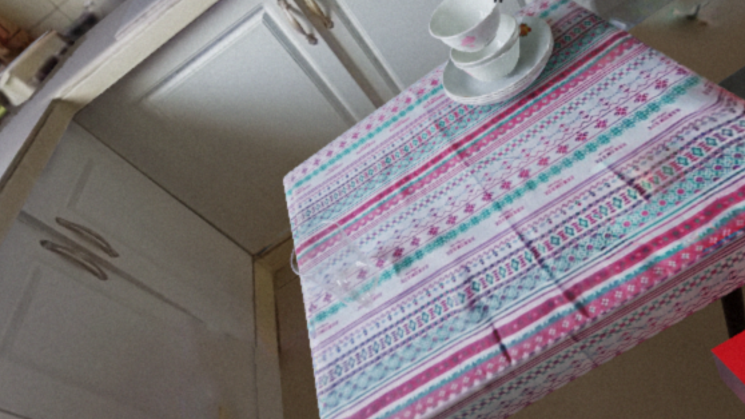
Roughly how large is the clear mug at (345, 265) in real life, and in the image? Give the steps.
Actual size ≈ 11.6 cm
Edge pixels: (300, 238), (376, 285)
Size in the image = √((376 − 300)² + (285 − 238)²) = 89 px
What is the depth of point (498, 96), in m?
0.711
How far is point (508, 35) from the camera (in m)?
0.762
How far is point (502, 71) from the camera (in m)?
0.737
